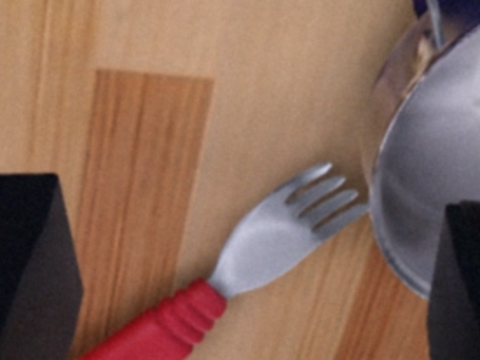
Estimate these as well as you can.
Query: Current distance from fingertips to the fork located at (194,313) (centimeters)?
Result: 14.6cm
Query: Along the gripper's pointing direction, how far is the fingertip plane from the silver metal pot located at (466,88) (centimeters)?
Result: 11.2cm
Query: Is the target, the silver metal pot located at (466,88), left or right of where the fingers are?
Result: right
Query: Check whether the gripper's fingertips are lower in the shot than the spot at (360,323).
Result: no
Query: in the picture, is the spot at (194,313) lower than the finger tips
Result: yes
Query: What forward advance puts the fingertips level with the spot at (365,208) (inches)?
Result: 4.1in
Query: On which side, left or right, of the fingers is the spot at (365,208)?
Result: right
